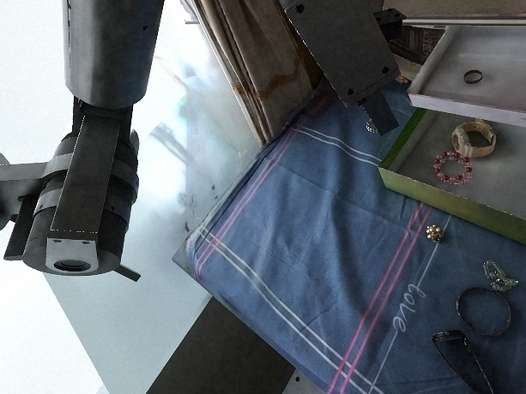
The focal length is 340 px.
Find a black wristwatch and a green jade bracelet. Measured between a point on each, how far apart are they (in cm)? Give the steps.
Black wristwatch: at (447, 336), depth ≈ 41.2 cm
Green jade bracelet: at (506, 280), depth ≈ 44.0 cm
Gap across the image ≈ 10.7 cm
Depth gap = 44.0 - 41.2 = 2.8 cm
Total distance = sqrt(gap across the image^2 + depth gap^2) = sqrt(10.7^2 + 2.8^2) = 11.1 cm
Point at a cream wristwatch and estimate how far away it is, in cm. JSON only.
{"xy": [467, 148], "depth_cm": 54.8}
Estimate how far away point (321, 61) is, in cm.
22.3
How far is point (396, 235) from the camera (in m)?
0.548
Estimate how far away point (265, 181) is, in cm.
74.3
